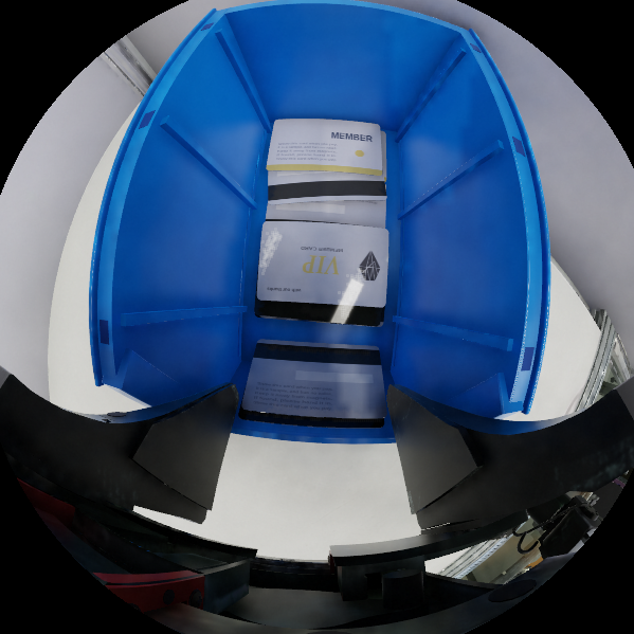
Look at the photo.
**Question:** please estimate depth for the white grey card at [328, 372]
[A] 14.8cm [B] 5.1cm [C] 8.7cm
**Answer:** A

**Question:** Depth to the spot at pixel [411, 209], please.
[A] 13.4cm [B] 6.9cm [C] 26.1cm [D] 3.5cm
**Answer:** A

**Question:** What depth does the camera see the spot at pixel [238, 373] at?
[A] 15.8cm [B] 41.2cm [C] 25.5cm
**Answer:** A

